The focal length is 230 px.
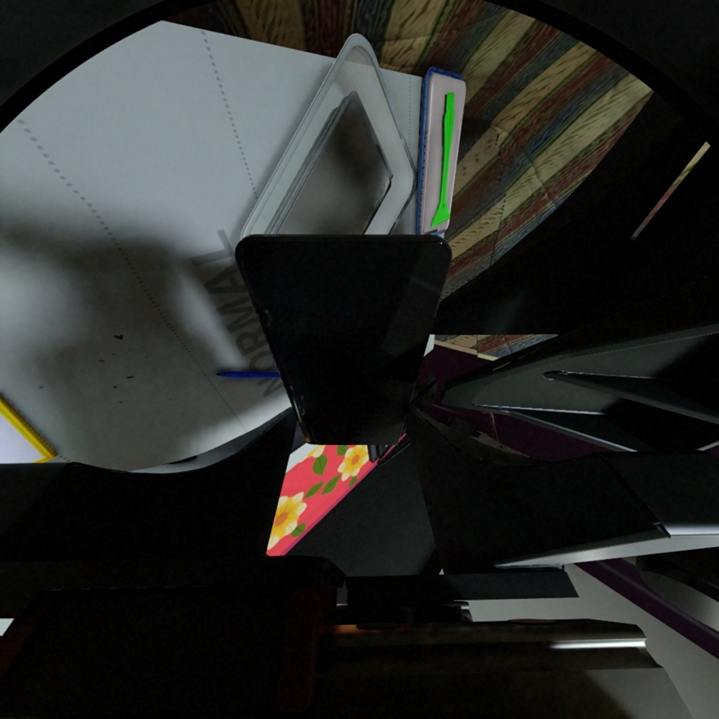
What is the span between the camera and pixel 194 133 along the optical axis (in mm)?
141

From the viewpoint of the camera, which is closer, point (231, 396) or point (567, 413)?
point (567, 413)

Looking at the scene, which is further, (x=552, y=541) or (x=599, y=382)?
(x=599, y=382)

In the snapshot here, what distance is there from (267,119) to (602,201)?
0.207 meters

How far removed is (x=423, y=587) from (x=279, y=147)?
261 millimetres

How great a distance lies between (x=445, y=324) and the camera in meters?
0.121

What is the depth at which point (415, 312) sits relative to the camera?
0.090 metres

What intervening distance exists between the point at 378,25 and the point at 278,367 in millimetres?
289

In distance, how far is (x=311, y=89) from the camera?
17.3cm

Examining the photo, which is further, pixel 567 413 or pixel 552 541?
pixel 567 413

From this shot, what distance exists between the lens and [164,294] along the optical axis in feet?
0.527

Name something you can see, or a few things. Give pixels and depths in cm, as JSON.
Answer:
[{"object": "silver phone", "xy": [354, 96], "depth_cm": 17.6}, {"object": "black phone screen", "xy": [313, 317], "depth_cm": 9.1}]

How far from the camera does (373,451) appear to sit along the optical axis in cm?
46.8

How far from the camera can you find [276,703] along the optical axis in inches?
0.78

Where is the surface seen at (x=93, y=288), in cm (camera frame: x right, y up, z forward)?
(-16.0, 4.3, 13.7)

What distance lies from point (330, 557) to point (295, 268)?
1040mm

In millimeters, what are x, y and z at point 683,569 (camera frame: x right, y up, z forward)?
(289, -188, 204)

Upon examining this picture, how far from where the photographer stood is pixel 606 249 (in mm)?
97
